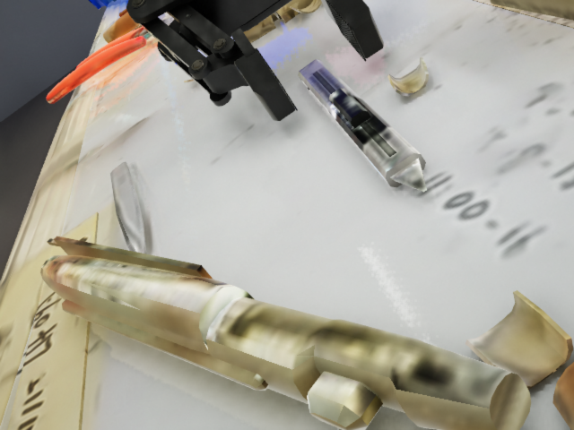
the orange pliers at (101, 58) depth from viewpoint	21.8 inches
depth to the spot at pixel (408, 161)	6.7 inches
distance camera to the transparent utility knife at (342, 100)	8.3 inches
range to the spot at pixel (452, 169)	6.5 inches
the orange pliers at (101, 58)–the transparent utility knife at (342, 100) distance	15.2 inches
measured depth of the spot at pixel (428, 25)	9.6 inches
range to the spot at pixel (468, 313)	4.9 inches
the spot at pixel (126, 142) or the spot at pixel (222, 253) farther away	the spot at pixel (126, 142)
